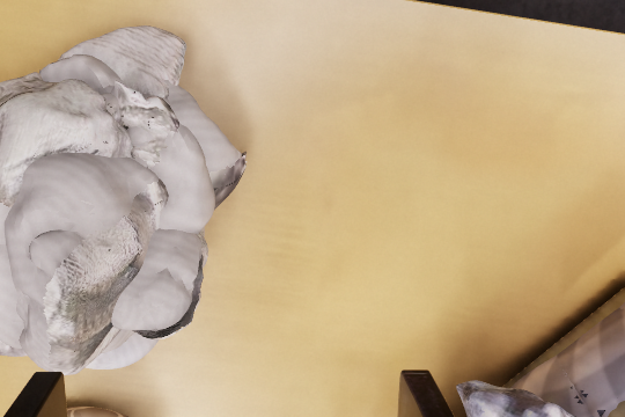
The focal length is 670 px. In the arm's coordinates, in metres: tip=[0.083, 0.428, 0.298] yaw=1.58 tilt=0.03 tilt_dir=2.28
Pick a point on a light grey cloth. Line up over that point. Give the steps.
Light grey cloth: at (81, 189)
Going straight down, the gripper lands at: (238, 197)
Error right in the picture ≈ -0.071 m
Error up in the picture ≈ 0.029 m
Picture right, in the arm's axes = (cos(yaw), sin(yaw)) = (cos(1.58), sin(1.58)) = (-0.009, 1.000)
Picture up, in the arm's axes = (-sin(yaw), cos(yaw)) = (-1.000, -0.009)
Move = error right × picture right + error up × picture up = -0.071 × (-0.009, 1.000) + 0.029 × (-1.000, -0.009) = (-0.028, -0.071) m
Goal = tip + move = (0.083, 0.428) + (-0.028, -0.071) = (0.055, 0.357) m
Length of the move = √((-0.028)² + (-0.071)²) = 0.076 m
Lined up before the move (within 0.02 m)? 0.076 ≥ 0.02, so no
